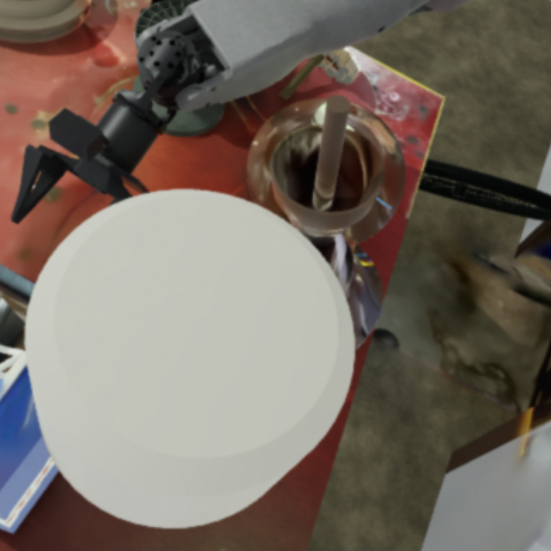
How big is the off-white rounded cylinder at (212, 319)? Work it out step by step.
Physical size ≈ 25.3 cm
Edge pixels: (60, 472), (300, 232)
Apparent size = √((300 - 60)² + (472 - 232)²) = 339 px
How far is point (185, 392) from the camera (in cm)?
45.5
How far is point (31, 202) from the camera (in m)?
0.69
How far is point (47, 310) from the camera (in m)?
0.47
